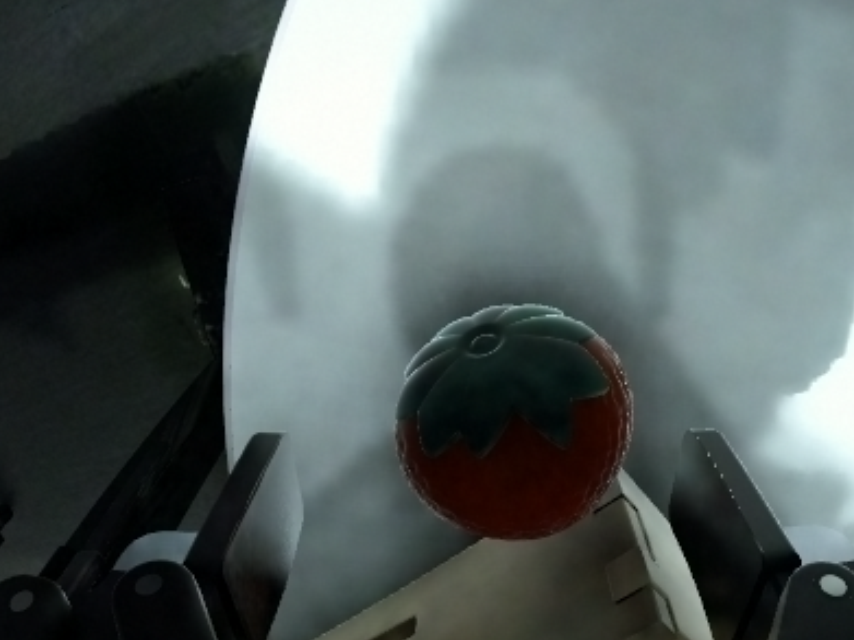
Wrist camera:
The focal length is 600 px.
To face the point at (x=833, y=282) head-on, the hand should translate 83 millimetres right and 32 millimetres up.
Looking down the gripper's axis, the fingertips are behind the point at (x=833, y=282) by 21 millimetres.
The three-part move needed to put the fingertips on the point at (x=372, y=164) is 23 millimetres left, 54 millimetres up and 21 millimetres forward.
